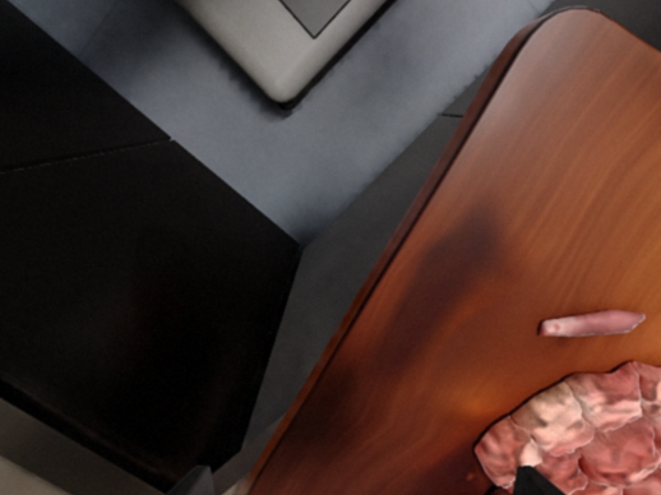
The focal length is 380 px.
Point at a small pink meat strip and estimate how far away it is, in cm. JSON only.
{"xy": [604, 323], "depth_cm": 18.3}
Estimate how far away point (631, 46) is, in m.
0.149
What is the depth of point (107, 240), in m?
0.481
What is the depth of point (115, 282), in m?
0.439
